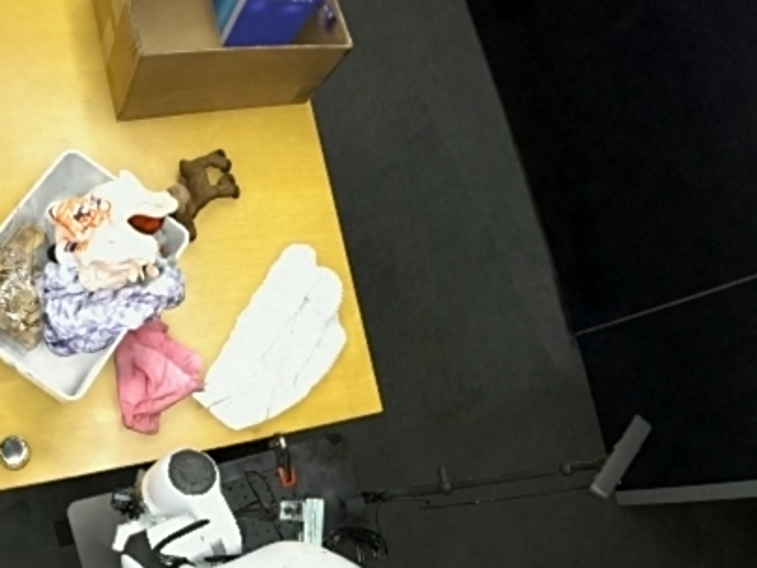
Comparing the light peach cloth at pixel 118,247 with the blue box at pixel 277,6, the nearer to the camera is the light peach cloth.
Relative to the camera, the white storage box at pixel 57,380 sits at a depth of 1.27 m.
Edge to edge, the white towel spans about 0.22 m.
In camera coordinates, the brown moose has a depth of 1.44 m.
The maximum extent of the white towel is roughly 0.40 m.
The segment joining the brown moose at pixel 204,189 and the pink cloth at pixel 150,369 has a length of 0.40 m.
